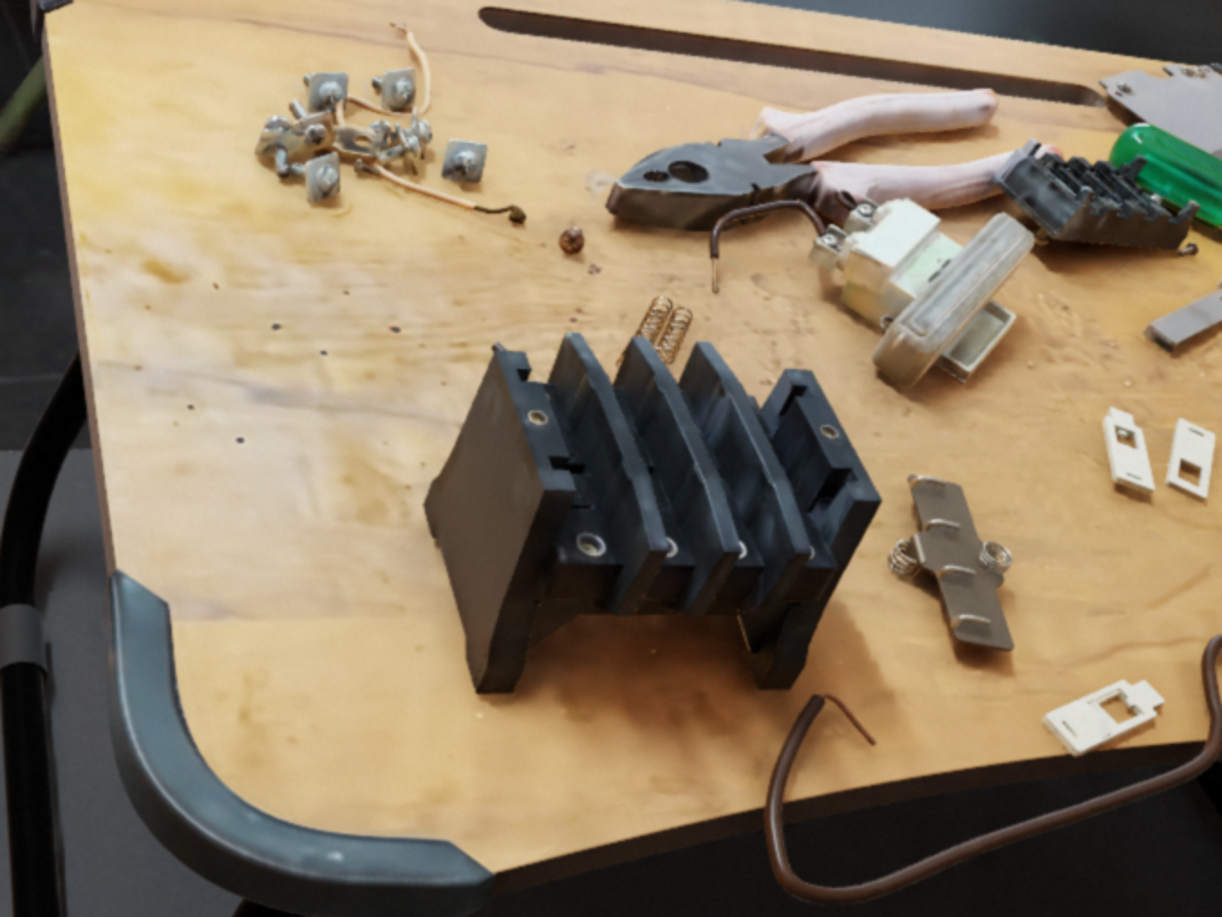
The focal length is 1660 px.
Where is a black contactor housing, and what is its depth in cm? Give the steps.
Location: (658, 472)
Endpoints: (424, 515), (878, 508)
Span in pixels = √((878 - 424)² + (515 - 508)²) = 454 px
Physical span ≈ 10.6 cm
Distance from the camera = focal length · physical span / span in pixels = 1660 · 10.6 / 454 = 38.8 cm
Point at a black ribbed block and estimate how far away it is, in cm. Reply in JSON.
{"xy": [1052, 181], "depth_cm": 57.8}
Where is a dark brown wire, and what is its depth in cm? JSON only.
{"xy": [1152, 787], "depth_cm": 40.9}
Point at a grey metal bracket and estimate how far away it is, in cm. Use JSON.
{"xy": [978, 567], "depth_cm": 44.1}
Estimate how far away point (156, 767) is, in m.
0.333
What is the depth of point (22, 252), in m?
1.531
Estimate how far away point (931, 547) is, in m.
0.442
